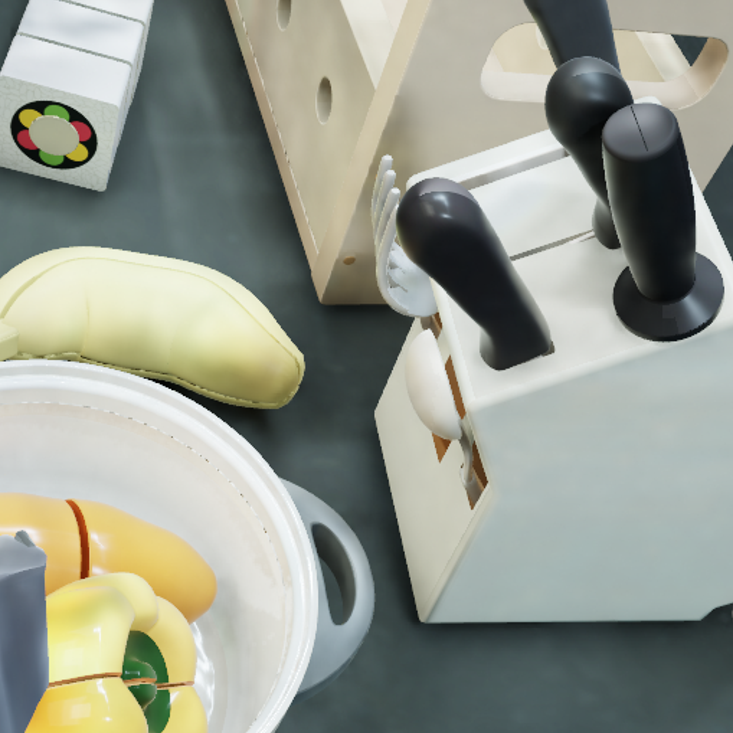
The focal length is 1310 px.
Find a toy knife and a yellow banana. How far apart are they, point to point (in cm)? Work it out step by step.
Toy knife: pixel (438, 229), depth ≈ 24.4 cm
Yellow banana: pixel (115, 295), depth ≈ 36.7 cm
Offset in the image plane ≈ 8.4 cm
Depth offset = 36.7 − 24.4 = 12.3 cm
Distance = √(offset in the image plane² + depth offset²) = √(8.4² + 12.3²) = 14.9 cm
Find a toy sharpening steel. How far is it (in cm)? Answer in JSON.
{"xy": [651, 310], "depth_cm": 27.6}
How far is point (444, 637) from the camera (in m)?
0.37
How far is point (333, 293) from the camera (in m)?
0.43
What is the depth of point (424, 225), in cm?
24.4
